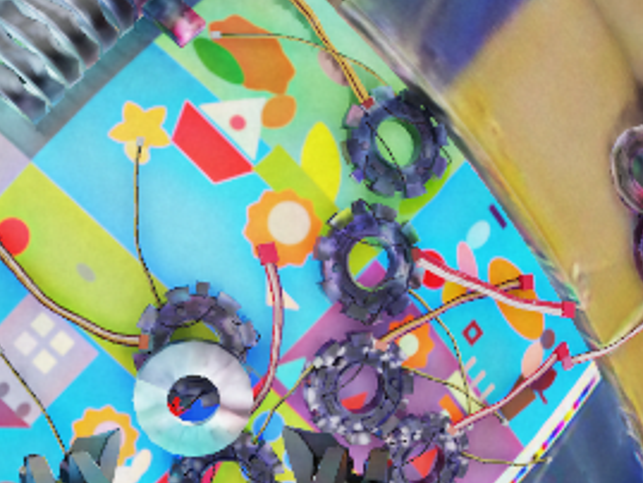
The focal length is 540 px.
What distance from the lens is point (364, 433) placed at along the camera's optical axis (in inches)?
11.40

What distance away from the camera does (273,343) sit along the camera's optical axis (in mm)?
275

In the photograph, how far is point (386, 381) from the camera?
295 mm

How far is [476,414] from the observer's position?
31.4 centimetres

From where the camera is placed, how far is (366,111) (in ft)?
0.968

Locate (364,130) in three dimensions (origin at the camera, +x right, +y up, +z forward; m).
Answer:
(0.025, 0.061, 0.299)

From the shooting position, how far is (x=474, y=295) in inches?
12.45

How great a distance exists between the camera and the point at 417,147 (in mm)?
309

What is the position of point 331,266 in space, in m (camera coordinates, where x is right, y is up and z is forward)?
(0.005, -0.013, 0.291)

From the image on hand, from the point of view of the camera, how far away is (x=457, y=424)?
0.309 metres
